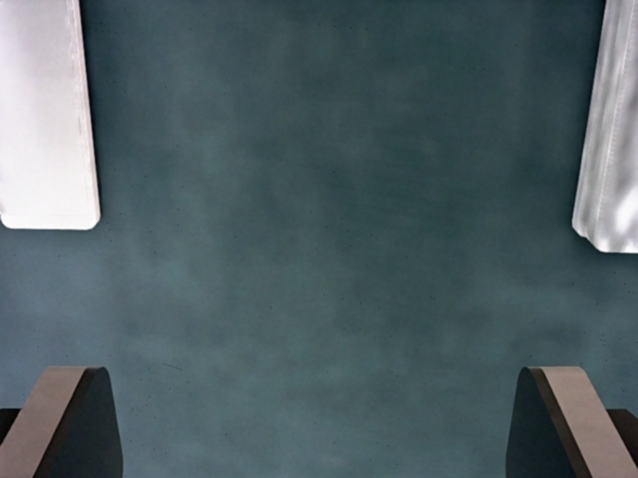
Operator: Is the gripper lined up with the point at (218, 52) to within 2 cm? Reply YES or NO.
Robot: NO
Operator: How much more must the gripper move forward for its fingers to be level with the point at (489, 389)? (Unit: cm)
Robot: 12 cm
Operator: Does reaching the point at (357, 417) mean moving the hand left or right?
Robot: Right
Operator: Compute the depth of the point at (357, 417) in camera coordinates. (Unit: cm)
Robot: 25 cm
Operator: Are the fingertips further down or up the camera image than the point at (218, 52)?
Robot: Down
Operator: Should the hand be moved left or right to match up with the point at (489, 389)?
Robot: Right
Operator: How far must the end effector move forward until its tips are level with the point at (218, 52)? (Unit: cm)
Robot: 13 cm
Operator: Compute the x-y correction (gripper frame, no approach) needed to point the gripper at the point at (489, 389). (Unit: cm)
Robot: 6 cm to the right, then 9 cm down
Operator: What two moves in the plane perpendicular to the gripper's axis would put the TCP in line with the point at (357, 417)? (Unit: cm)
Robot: 1 cm to the right, then 10 cm down
